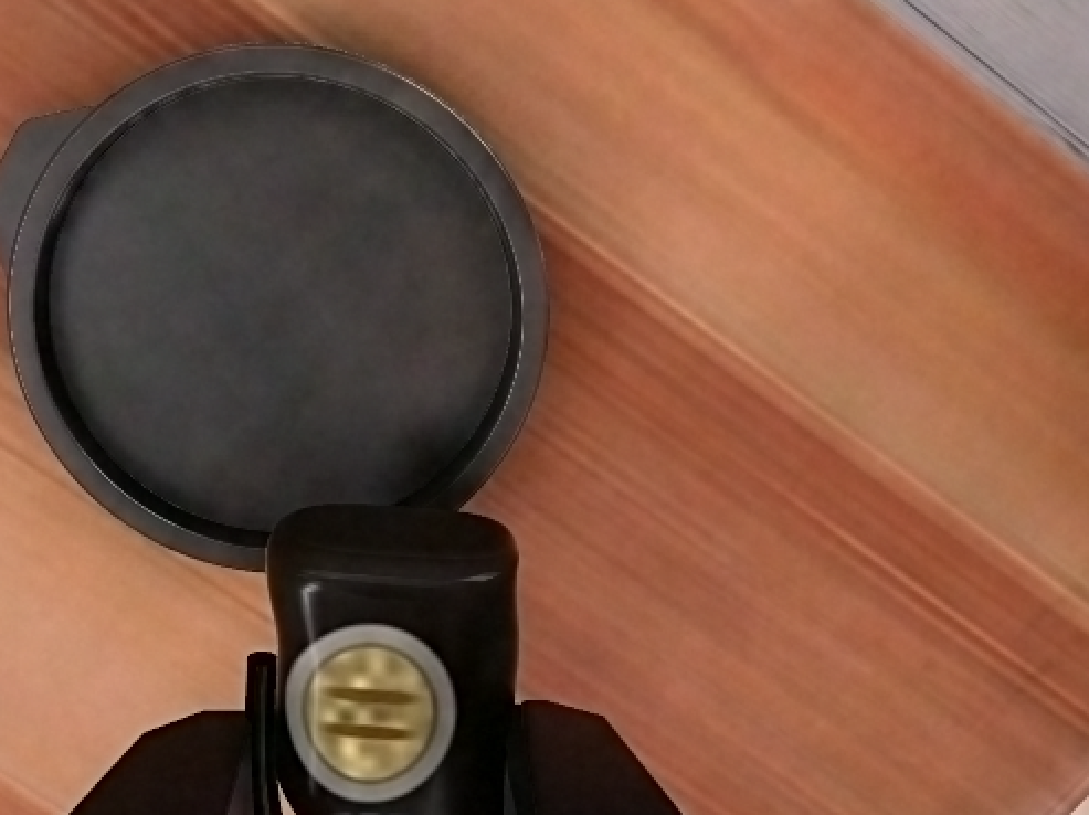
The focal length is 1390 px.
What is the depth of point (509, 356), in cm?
17.6
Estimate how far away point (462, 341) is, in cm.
17.6
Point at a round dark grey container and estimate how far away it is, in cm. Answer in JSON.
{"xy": [162, 237], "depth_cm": 17.2}
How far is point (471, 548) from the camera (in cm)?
15.1
